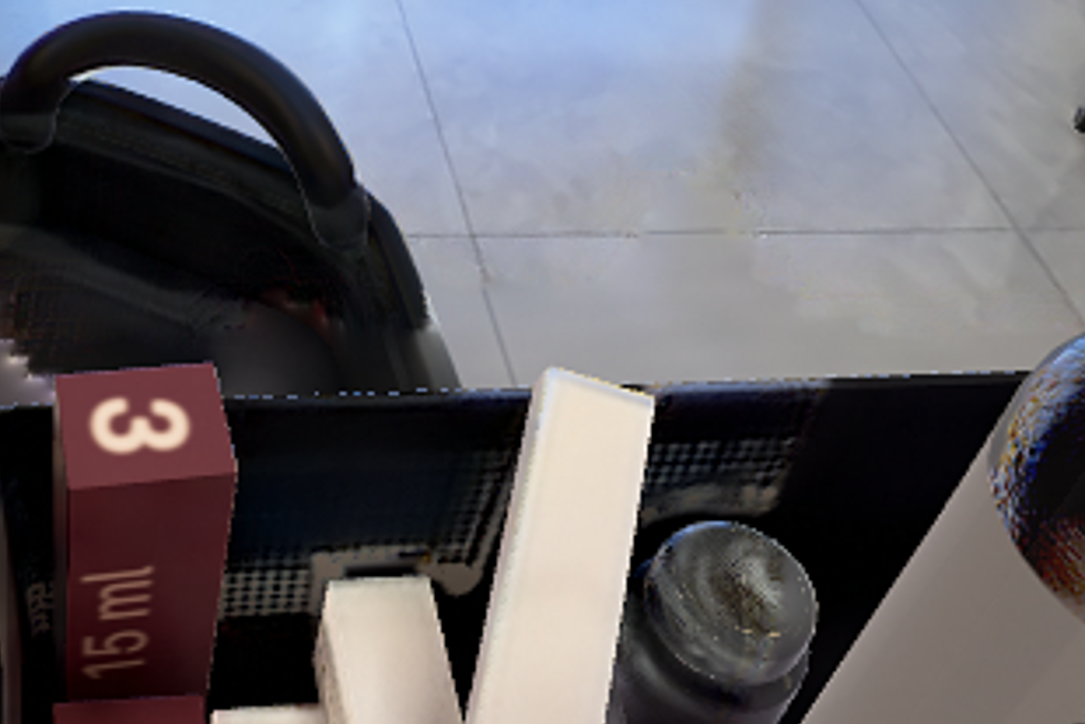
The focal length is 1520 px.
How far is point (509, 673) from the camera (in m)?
0.234
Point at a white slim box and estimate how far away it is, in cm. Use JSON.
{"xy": [565, 501], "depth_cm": 24.9}
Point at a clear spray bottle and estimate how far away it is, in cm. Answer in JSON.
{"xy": [1030, 694], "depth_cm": 17.5}
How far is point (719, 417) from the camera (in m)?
0.276
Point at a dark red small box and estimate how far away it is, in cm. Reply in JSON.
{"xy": [134, 480], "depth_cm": 21.9}
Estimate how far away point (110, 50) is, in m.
0.714
